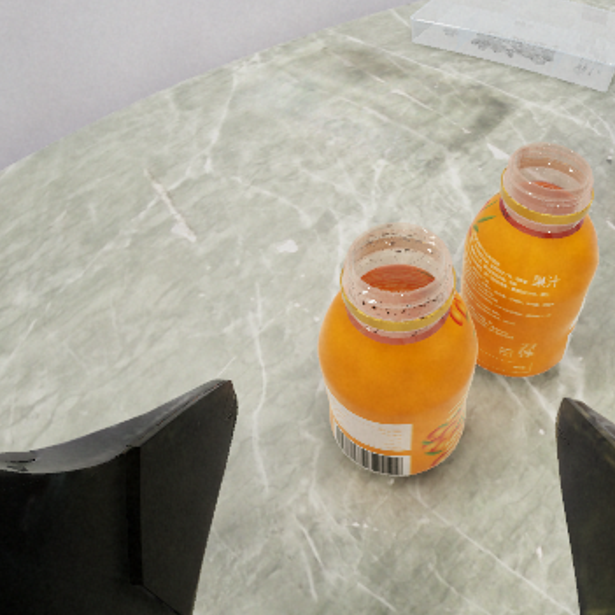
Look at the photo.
Is the spot at (167, 361) at a shallower depth than the clear plastic case at (473, 11)? (Y/N)
Y

What depth would a depth sensor at the camera report for the spot at (591, 593)?
approximately 10.3 cm

Judging from the image, how far is the clear plastic case at (473, 11) from the spot at (177, 298)?
approximately 42.1 cm

Tell me if the spot at (177, 298) is farther away than the spot at (263, 84). (Y/N)
N

